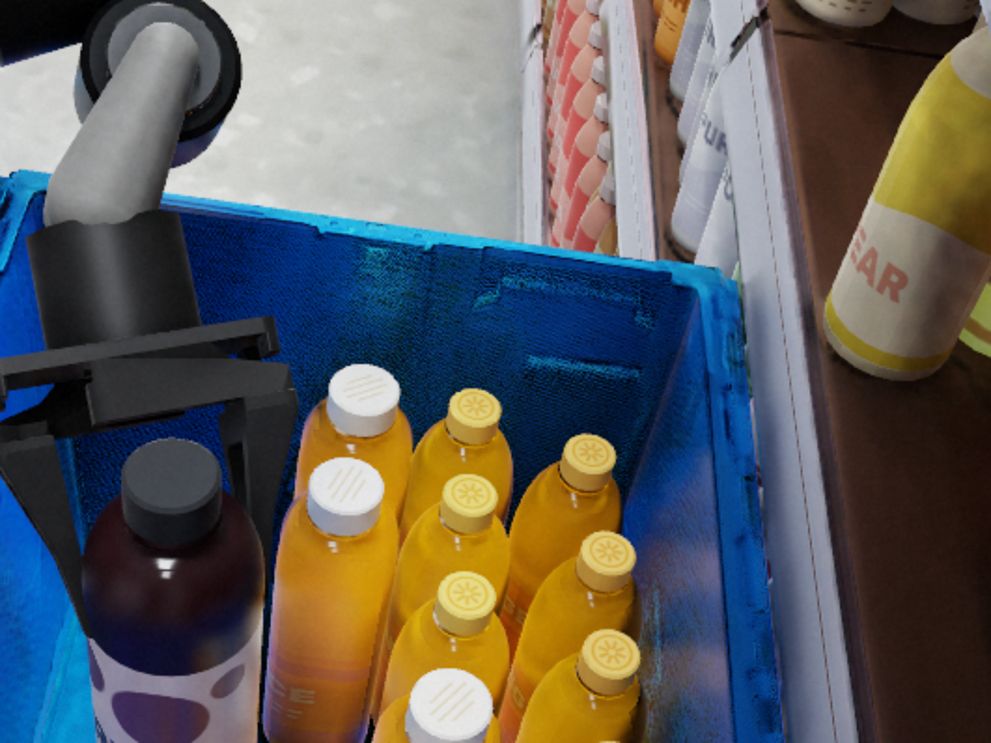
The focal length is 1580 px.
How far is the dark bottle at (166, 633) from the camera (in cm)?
56.8
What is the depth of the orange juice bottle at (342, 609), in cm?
88.5
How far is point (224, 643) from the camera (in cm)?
55.6
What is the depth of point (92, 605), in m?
0.548
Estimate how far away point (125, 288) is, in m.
0.555
